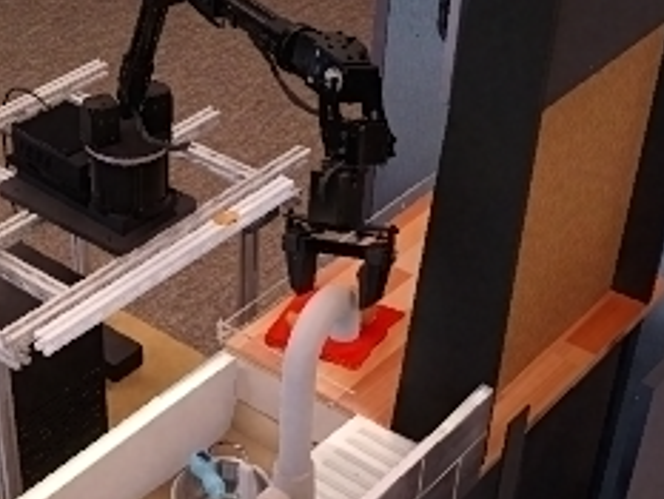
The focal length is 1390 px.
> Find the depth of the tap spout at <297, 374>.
roughly 1.07 m
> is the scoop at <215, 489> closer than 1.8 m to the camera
yes
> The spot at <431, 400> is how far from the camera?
roughly 1.25 m
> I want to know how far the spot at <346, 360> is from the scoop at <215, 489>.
roughly 0.18 m
